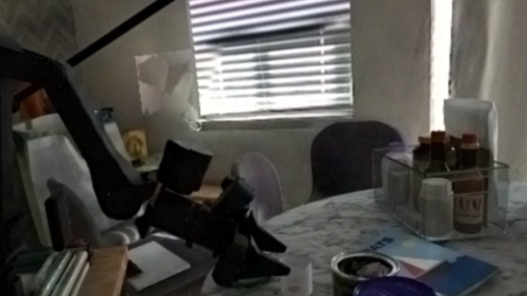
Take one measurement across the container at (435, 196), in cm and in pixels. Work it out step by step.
True size ≈ 26.7 cm
Endpoints: (373, 190), (508, 205)
Apparent size = √((508 - 373)² + (205 - 190)²) = 136 px
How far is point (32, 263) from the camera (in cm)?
84.2
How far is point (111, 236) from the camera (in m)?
1.76
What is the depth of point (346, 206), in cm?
96.5
